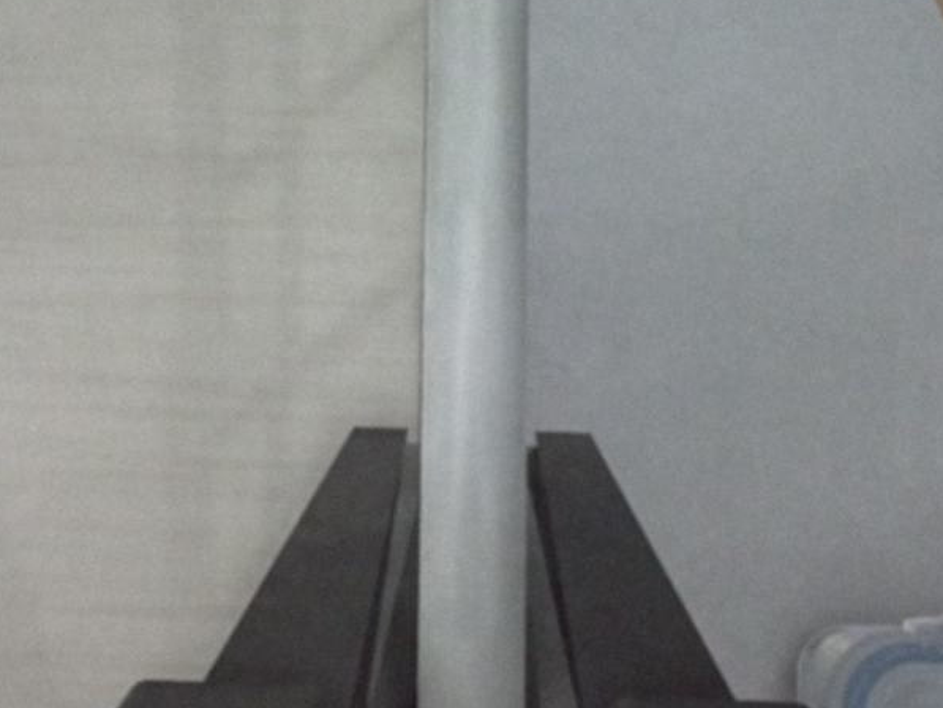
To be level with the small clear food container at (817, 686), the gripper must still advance 158 mm.
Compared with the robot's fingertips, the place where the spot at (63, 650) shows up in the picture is lower.
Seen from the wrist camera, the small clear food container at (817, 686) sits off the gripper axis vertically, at 129 mm down.
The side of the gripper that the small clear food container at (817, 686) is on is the right.
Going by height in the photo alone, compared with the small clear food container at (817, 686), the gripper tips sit higher.
